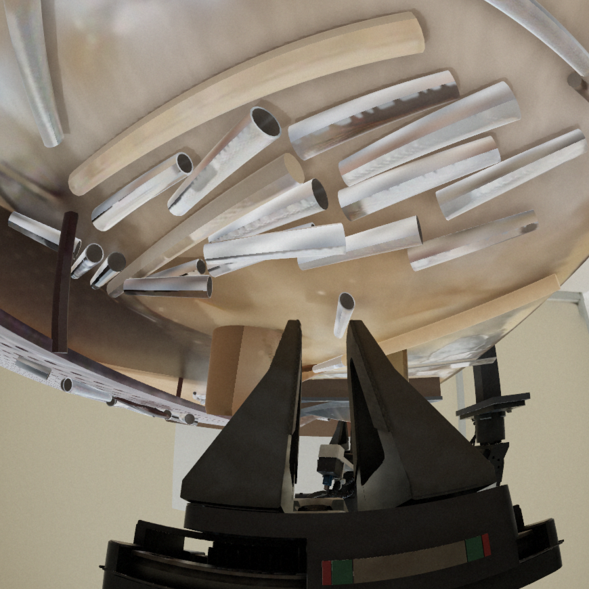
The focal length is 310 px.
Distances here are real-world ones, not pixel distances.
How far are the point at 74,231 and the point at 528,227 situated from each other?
0.466 ft

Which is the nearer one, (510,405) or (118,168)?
(118,168)

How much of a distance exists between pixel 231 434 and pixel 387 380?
4.5 centimetres

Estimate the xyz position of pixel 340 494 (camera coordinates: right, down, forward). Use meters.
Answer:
(0.071, 0.316, 0.419)

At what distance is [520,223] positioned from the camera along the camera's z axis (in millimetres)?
71

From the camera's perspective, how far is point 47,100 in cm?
4.5

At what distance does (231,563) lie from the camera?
6.9cm

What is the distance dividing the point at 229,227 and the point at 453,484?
0.085 m

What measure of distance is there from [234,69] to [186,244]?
5.5 cm

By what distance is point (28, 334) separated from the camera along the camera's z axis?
0.066 m

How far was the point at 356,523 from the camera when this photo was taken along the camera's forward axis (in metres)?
0.047

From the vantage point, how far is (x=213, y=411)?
0.500 feet

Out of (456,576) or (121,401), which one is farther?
(121,401)

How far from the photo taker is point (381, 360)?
93 millimetres

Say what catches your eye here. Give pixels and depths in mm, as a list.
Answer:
- long wooden rod (302, 63): 41 mm
- silver metal tube (340, 325): 142 mm

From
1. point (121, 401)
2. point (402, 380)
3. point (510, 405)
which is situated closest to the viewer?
point (402, 380)

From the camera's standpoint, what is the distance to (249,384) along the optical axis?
0.156 meters

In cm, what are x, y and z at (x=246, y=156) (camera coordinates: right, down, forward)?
(-1.0, -2.9, 6.0)
